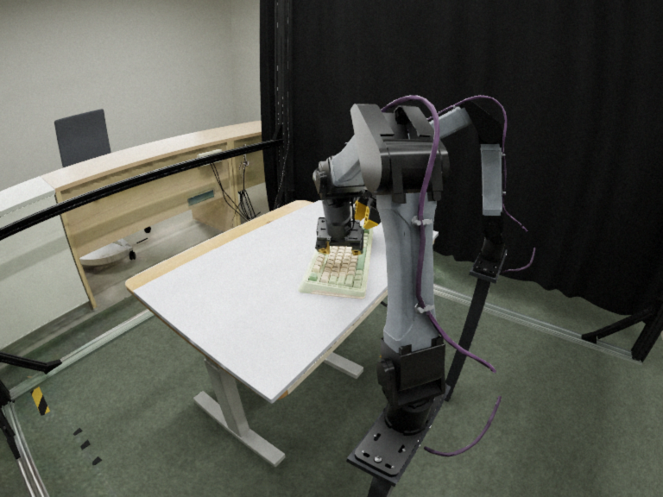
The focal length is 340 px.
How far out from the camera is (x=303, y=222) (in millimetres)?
1148

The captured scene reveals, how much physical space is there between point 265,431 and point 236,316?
645 millimetres

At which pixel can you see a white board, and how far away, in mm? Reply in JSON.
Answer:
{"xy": [230, 320], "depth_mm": 685}

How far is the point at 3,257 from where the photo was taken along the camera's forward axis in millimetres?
1096

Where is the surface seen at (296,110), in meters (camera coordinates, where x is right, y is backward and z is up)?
(-0.226, -2.052, 0.897)

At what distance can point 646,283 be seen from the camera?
1202 mm

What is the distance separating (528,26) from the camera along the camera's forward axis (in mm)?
1114

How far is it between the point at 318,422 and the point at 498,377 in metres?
0.805

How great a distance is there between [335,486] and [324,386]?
439 mm

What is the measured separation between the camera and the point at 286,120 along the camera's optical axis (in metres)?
2.037

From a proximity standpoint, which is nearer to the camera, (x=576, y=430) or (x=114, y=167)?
(x=576, y=430)

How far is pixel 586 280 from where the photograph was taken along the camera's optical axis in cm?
142.9

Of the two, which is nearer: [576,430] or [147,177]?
[576,430]

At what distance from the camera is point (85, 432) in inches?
37.07

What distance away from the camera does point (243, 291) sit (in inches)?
30.79

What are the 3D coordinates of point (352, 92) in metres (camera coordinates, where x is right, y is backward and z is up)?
(0.123, -1.815, 0.905)

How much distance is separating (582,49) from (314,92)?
1544mm

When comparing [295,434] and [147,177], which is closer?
[295,434]
